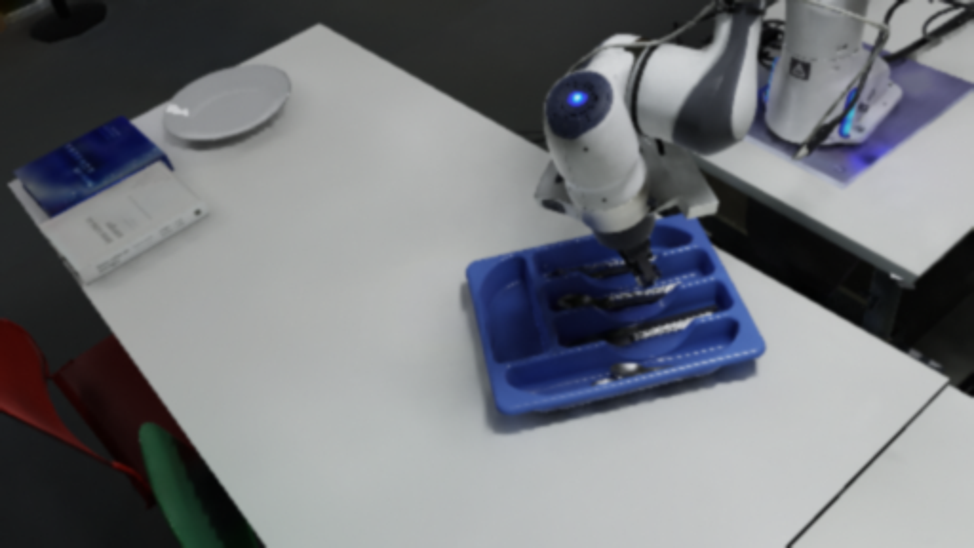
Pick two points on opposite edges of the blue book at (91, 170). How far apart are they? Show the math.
Real size ≈ 23.3 cm
Opposite edges: (34, 199), (151, 140)
Apparent size = √((151 - 34)² + (199 - 140)²) = 131 px
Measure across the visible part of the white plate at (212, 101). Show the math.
Real size ≈ 26.5 cm
Opposite edges: (163, 123), (290, 81)
Apparent size = √((290 - 163)² + (123 - 81)²) = 134 px
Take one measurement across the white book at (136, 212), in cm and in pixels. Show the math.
Real size ≈ 24.0 cm
Opposite edges: (61, 256), (187, 184)
Apparent size = √((187 - 61)² + (256 - 184)²) = 145 px
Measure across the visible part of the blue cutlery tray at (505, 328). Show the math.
Real size ≈ 34.7 cm
Opposite edges: (481, 343), (733, 285)
Apparent size = √((733 - 481)² + (343 - 285)²) = 259 px
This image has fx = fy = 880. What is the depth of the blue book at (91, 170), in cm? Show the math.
Distance from the camera = focal length × real size / apparent size = 880 × 23.3 / 131 = 156.5 cm
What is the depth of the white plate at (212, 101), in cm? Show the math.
Distance from the camera = focal length × real size / apparent size = 880 × 26.5 / 134 = 174.0 cm
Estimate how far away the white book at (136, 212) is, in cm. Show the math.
Distance from the camera = focal length × real size / apparent size = 880 × 24.0 / 145 = 145.7 cm
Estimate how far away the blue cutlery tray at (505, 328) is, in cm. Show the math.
Distance from the camera = focal length × real size / apparent size = 880 × 34.7 / 259 = 117.9 cm
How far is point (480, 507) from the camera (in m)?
1.05
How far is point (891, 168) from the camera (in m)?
1.33
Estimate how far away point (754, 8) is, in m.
0.84
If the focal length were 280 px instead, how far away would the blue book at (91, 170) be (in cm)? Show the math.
Distance from the camera = focal length × real size / apparent size = 280 × 23.3 / 131 = 49.8 cm
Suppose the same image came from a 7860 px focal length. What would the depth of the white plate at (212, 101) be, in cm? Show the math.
Distance from the camera = focal length × real size / apparent size = 7860 × 26.5 / 134 = 1554.4 cm
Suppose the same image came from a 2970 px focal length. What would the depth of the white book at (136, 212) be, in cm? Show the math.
Distance from the camera = focal length × real size / apparent size = 2970 × 24.0 / 145 = 491.6 cm
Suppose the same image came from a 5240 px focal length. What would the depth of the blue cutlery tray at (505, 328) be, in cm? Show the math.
Distance from the camera = focal length × real size / apparent size = 5240 × 34.7 / 259 = 702.0 cm
